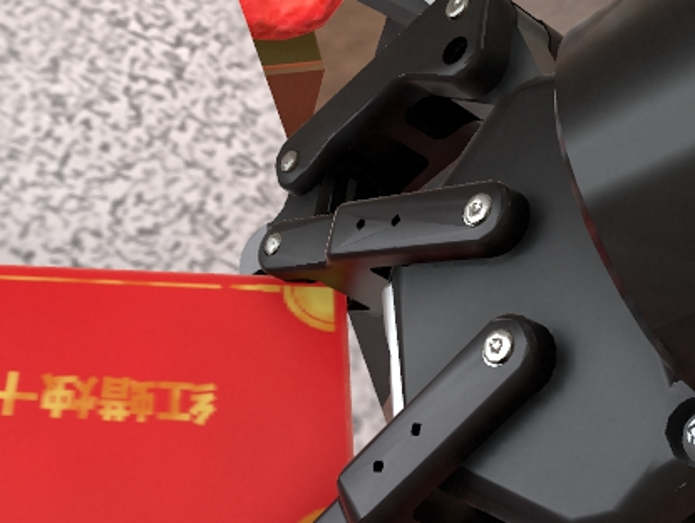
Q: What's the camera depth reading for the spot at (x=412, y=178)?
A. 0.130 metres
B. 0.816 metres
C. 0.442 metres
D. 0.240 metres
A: D
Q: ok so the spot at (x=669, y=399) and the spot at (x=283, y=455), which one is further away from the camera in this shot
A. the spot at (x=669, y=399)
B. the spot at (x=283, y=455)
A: B
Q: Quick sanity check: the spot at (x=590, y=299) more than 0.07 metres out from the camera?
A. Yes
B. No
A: A
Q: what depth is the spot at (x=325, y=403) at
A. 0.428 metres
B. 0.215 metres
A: B
